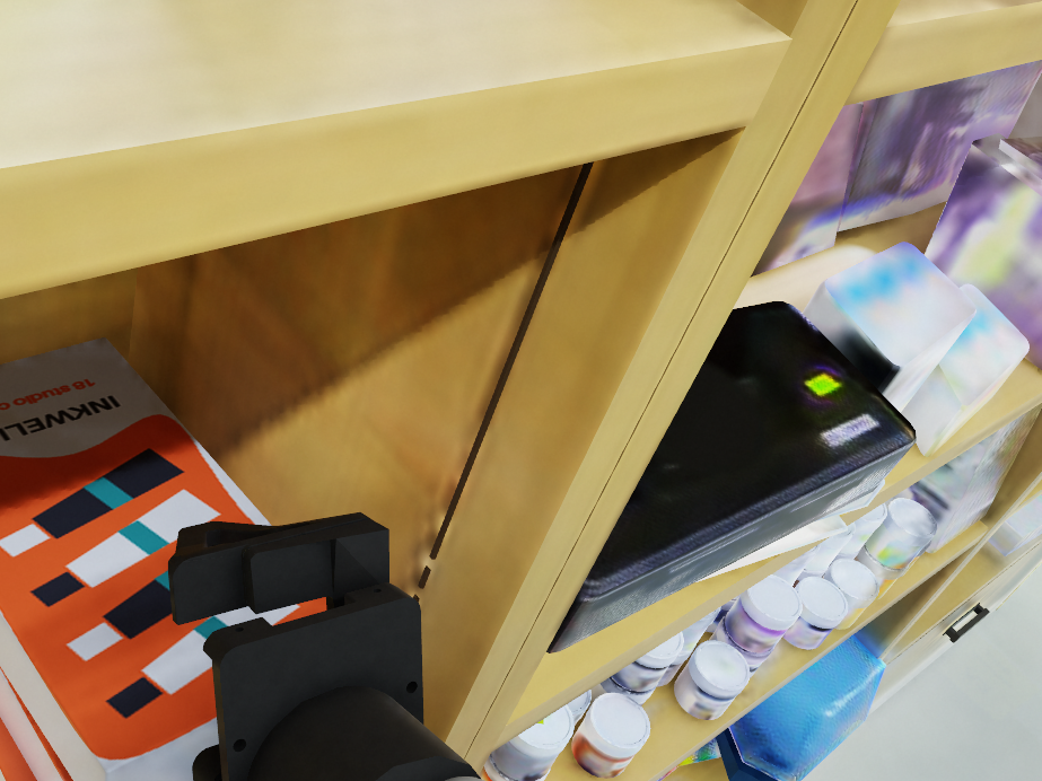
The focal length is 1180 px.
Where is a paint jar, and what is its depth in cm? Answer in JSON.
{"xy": [916, 528], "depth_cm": 117.1}
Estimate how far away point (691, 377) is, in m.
0.419
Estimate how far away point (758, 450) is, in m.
0.624
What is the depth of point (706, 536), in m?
0.568
